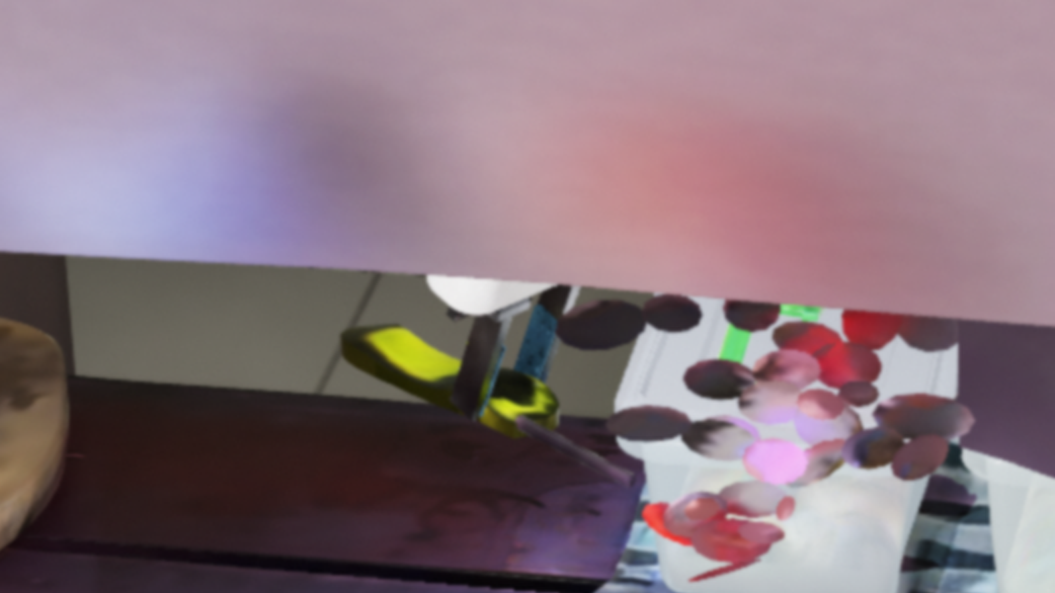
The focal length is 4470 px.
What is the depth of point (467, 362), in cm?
250.9
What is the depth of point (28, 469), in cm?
265.3
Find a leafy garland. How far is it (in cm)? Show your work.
Location: (599, 315)
Edge pixels: (555, 329), (702, 315)
Apparent size = √((702 − 555)² + (329 − 315)²) = 148 px
Real size ≈ 6.6 cm
Distance = focal length × real size / apparent size = 4470 × 6.6 / 148 = 199.3 cm
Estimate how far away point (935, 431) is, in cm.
190.4
